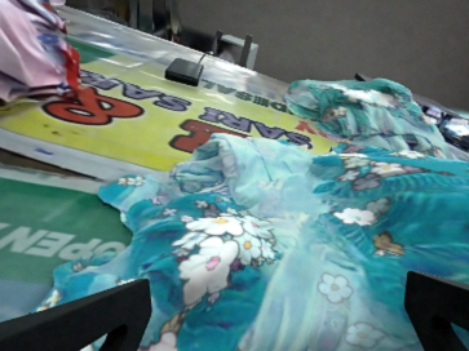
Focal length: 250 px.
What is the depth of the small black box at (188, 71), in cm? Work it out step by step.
Physical size ≈ 6.7 cm
Edge pixels: (168, 67), (201, 75)
Size in the image = √((201 - 168)² + (75 - 67)²) = 34 px
Depth = focal length · physical size / size in the image = 250 · 6.7 / 34 = 49.3 cm
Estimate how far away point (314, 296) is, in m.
0.118
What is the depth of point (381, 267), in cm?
12.1
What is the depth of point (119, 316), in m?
0.070
